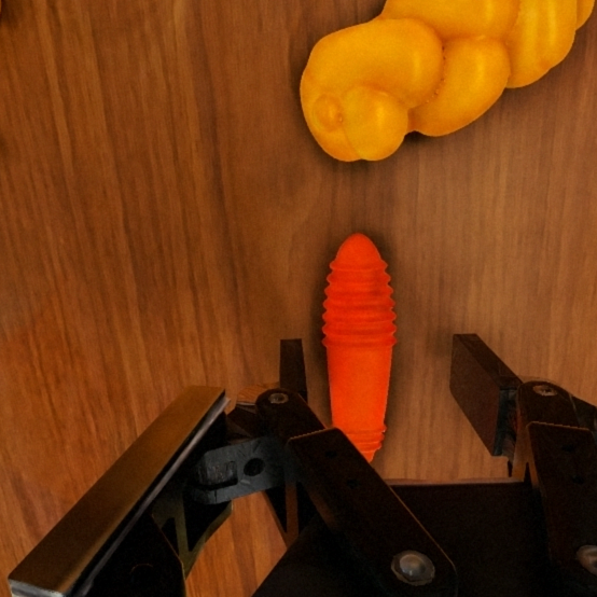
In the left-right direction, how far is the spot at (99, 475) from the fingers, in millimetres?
Left: 102 millimetres.
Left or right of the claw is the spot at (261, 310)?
Left.
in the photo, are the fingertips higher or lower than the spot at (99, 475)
Higher.
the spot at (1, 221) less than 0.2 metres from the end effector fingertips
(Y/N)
Y.
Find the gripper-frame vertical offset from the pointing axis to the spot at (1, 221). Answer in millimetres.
Up: 45 millimetres.
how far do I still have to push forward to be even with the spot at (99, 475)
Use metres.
0.008 metres.
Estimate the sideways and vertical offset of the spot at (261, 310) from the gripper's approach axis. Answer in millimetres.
Left: 38 millimetres, up: 14 millimetres.
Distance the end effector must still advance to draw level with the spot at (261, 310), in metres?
0.008 metres.
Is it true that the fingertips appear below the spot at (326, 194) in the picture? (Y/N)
Y.
